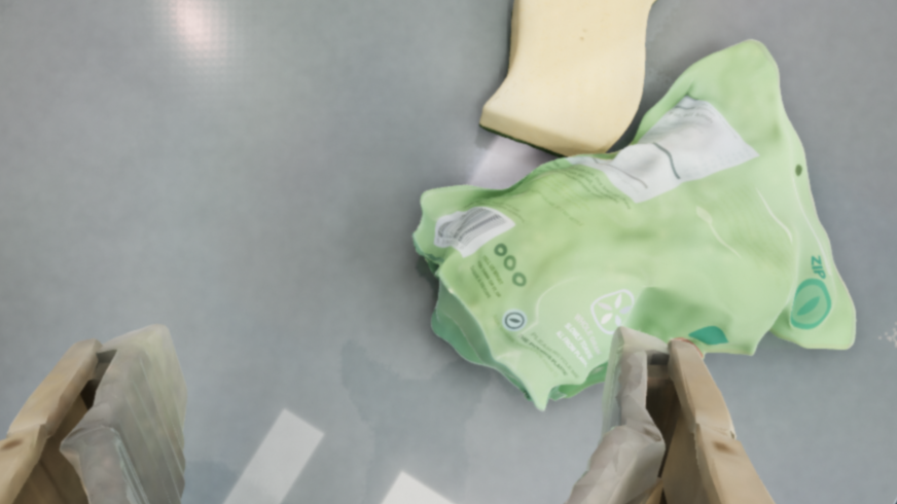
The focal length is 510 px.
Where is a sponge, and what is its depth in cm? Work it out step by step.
Pixel: (583, 91)
Opposite edges: (511, 28), (644, 67)
Apparent size = √((644 - 511)² + (67 - 28)²) = 139 px
Physical size ≈ 7.2 cm
Distance from the camera = focal length × physical size / apparent size = 510 × 7.2 / 139 = 26.4 cm
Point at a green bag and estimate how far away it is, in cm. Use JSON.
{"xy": [630, 247], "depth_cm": 21.6}
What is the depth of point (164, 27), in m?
0.287
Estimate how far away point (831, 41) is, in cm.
28.7
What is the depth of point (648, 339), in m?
0.110
